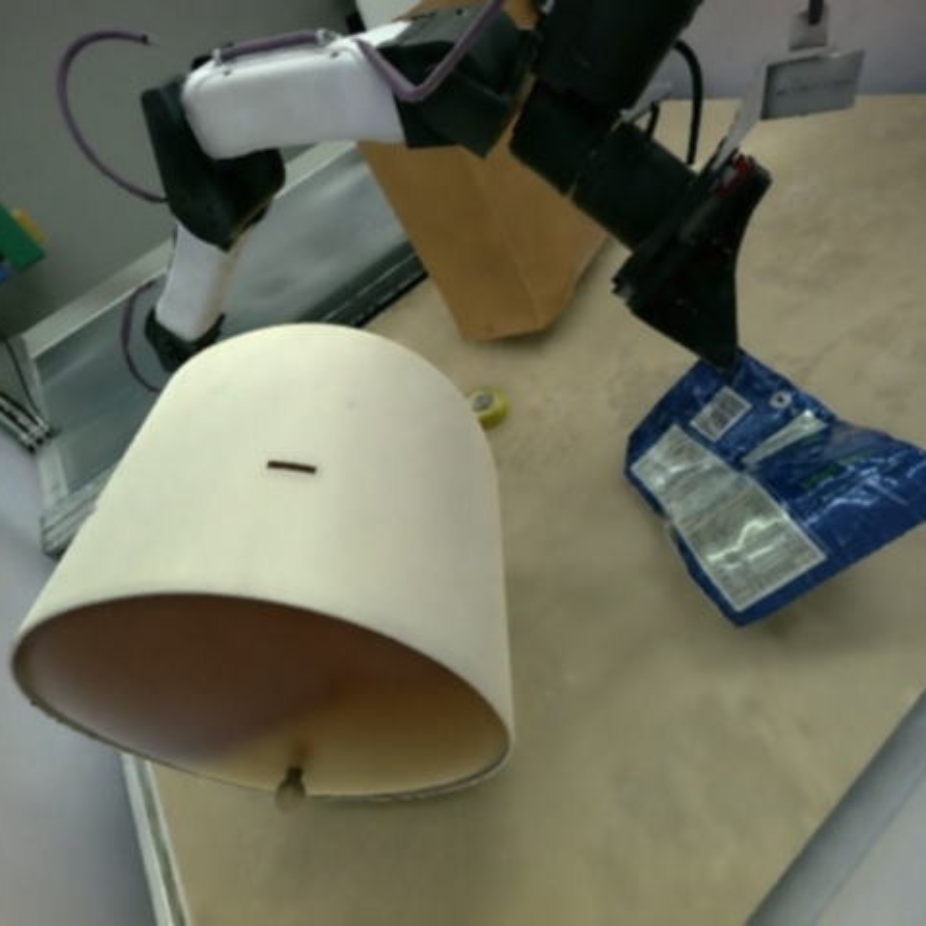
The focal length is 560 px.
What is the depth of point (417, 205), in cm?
58.4
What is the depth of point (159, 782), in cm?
44.3
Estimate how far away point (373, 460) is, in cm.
25.6
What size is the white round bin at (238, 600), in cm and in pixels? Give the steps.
True span: about 25.5 cm
Opposite edges: (228, 785), (396, 343)
Apparent span = sqrt((396 - 228)^2 + (785 - 343)^2) = 473 px
